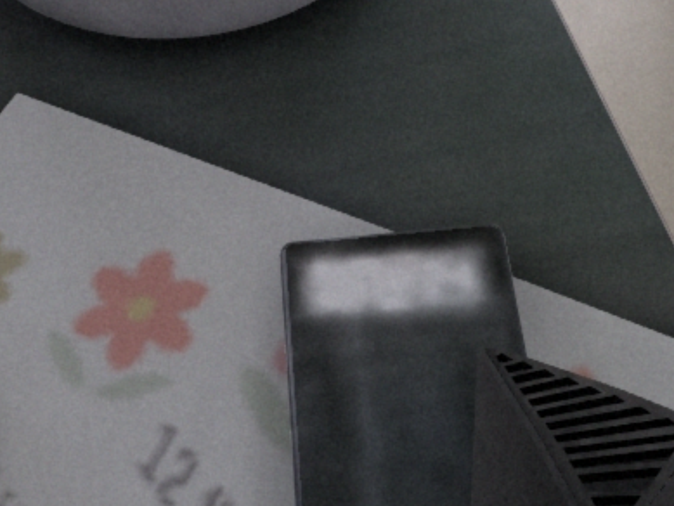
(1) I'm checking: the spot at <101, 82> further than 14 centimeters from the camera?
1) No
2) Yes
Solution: 2
